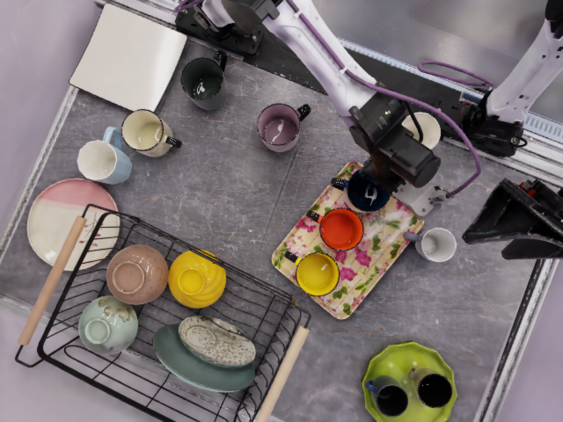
(1) What's the depth of the white square slab near (125, 50) in this frame in millimeters? Just the number.
Solution: 984
(2) The black dish rack near (38, 309) or the light blue mug near (104, 162): which one is nearer the camera?
Solution: black dish rack
(3) How far into the scene is the surface at (482, 229), counting from the camera in millimeters? Just the number.
Solution: 496
